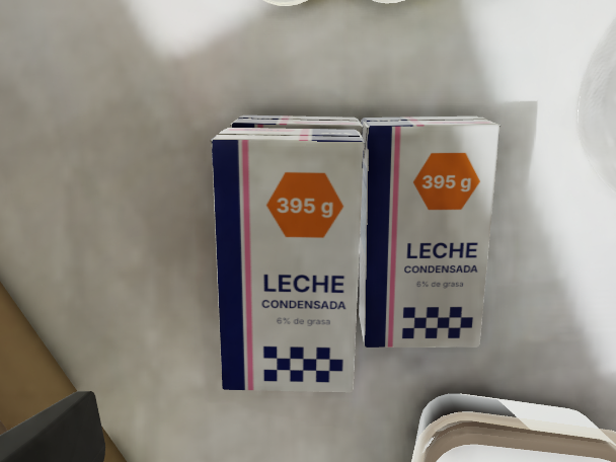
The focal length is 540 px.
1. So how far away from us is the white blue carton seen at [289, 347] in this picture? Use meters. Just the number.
0.244
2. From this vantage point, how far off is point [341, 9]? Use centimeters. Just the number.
27.4
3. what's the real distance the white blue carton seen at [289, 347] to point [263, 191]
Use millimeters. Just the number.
72
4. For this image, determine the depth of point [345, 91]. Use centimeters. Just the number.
28.6
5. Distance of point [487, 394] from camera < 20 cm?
nope
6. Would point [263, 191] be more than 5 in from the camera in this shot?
yep
